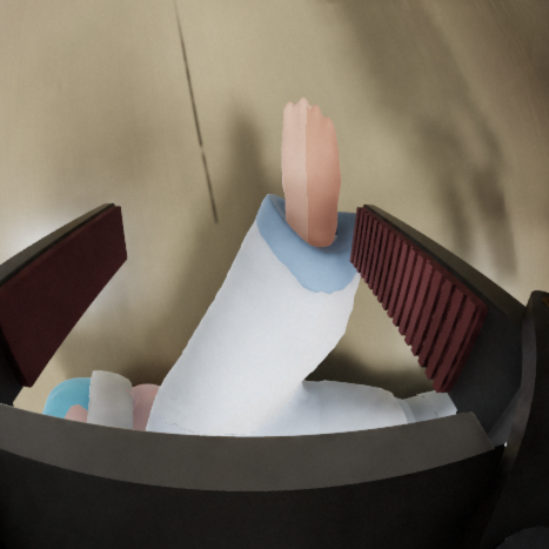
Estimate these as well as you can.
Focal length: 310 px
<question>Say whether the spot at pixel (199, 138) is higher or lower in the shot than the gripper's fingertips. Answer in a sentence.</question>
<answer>The spot at pixel (199, 138) is higher in the shot.</answer>
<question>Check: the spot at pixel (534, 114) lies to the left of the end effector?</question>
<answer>no</answer>
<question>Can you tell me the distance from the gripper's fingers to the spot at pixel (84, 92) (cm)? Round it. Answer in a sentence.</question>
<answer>Distance from the claw tips to the spot at pixel (84, 92) is estimated at 25 centimeters.</answer>
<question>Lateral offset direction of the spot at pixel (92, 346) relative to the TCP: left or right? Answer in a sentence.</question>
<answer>Relative to the gripper, the spot at pixel (92, 346) is on the left.</answer>
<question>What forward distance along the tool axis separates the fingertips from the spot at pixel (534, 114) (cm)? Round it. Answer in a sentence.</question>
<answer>Moving straight along its axis, the tool tip reaches the level of the spot at pixel (534, 114) after 7 centimeters.</answer>
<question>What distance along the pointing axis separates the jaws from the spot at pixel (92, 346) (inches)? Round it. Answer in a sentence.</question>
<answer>Measured along the approach axis, the fingertips are short of the spot at pixel (92, 346) by 4 inches.</answer>
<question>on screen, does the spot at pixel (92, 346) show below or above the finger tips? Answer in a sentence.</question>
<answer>In the image, the spot at pixel (92, 346) is below the finger tips.</answer>
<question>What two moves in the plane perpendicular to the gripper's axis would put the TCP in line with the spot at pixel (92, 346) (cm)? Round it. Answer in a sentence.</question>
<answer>The sideways and vertical offset from the gripper's axis to the spot at pixel (92, 346) is 15 centimeters to the left and 15 centimeters down.</answer>
